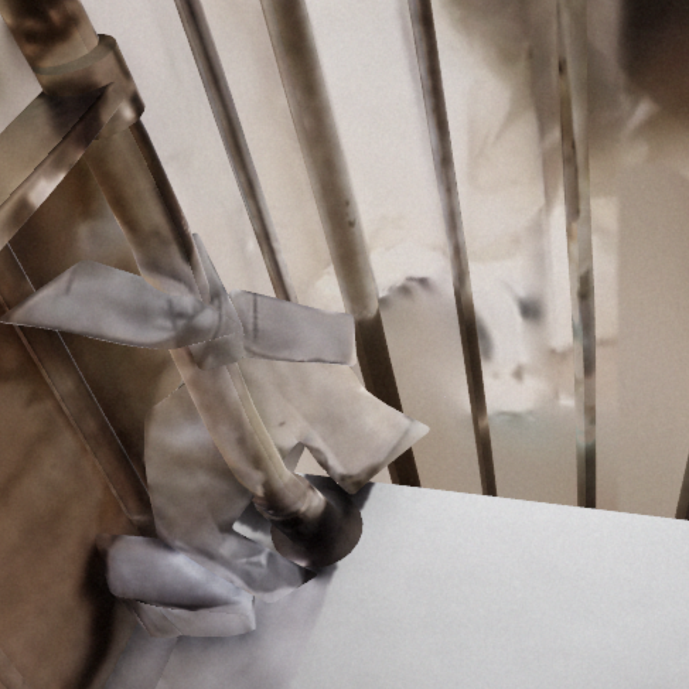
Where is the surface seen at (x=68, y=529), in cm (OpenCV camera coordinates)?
(-13.6, 9.1, 44.3)

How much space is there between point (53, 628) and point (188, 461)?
10.0 cm

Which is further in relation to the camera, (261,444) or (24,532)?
(261,444)

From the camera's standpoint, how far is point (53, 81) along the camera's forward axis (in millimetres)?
292

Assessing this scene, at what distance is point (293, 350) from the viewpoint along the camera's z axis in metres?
0.393

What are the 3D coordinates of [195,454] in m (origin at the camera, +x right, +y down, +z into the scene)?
(-0.077, 0.057, 0.461)

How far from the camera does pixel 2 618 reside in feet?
1.335

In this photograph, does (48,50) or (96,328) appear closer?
(48,50)

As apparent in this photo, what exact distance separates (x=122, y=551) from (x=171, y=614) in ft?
0.135

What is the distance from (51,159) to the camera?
0.854 ft

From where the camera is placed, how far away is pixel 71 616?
0.452 metres

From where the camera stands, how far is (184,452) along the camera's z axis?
1.507 ft

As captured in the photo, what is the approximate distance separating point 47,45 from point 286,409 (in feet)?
0.804

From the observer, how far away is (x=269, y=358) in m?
0.389

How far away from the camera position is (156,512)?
1.476 feet

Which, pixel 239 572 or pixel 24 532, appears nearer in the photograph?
pixel 24 532

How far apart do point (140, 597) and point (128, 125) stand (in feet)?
0.793

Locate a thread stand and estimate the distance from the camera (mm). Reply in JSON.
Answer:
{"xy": [106, 96], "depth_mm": 292}
